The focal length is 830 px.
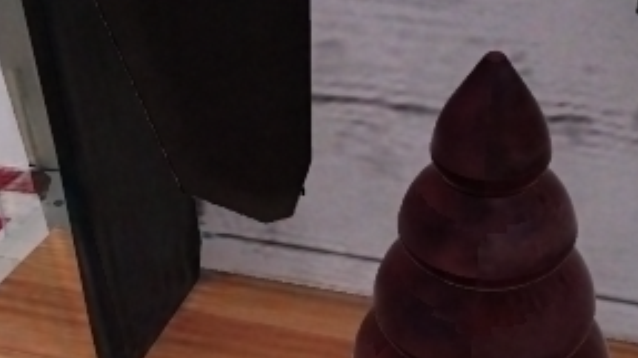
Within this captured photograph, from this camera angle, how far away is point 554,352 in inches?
3.61

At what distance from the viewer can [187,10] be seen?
0.06 metres

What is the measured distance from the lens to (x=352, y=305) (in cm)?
25.2

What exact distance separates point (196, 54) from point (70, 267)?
227 millimetres

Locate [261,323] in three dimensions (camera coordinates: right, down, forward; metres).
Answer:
(-0.016, 0.043, 0.248)

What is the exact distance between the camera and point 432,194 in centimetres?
9.2

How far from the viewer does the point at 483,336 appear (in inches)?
3.57

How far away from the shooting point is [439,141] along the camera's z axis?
88 millimetres

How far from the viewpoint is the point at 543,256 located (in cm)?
8.8

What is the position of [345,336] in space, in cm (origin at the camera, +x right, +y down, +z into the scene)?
(0.8, 4.6, 24.1)

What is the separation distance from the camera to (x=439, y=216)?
9.0 cm

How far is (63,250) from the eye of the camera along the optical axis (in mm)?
283

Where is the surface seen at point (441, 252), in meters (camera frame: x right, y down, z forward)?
(0.013, 0.008, 0.089)
